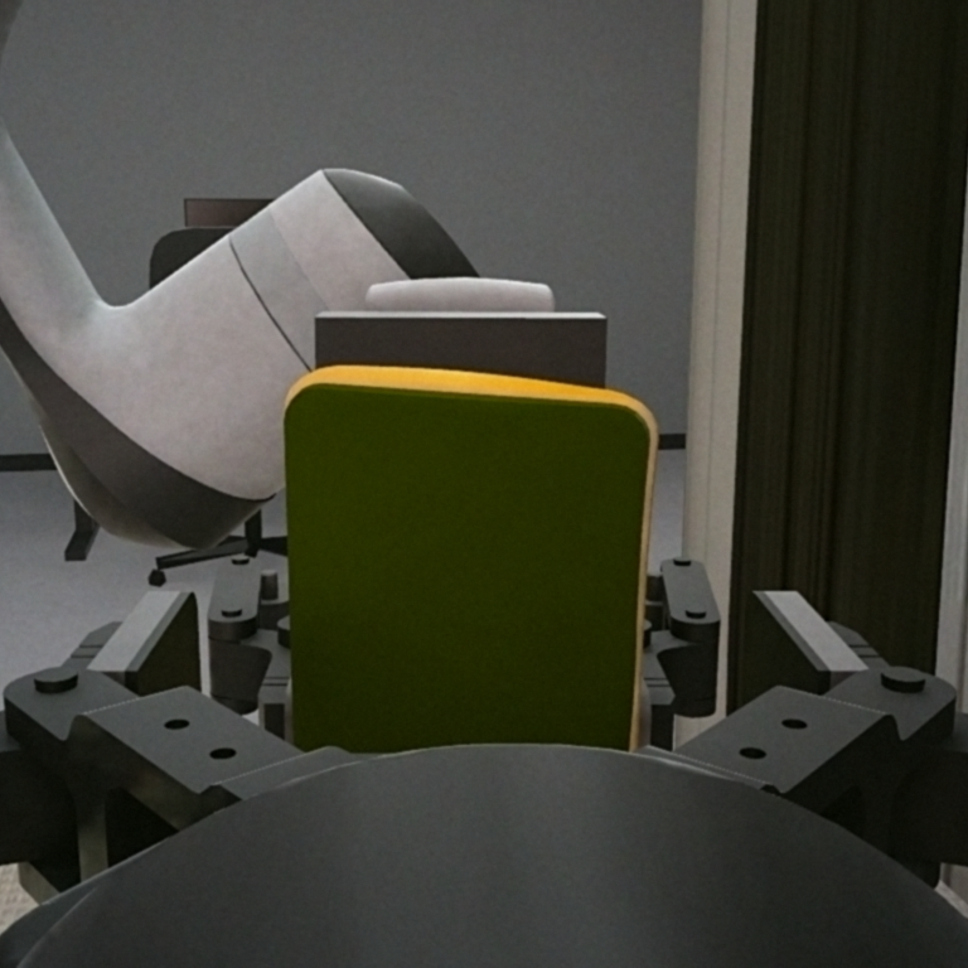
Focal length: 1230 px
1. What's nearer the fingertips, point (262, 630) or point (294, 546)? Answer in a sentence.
The answer is point (294, 546).
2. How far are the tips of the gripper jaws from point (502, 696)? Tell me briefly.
roughly 4cm
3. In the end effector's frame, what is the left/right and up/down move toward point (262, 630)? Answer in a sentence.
Move 5cm to the left and 3cm down.
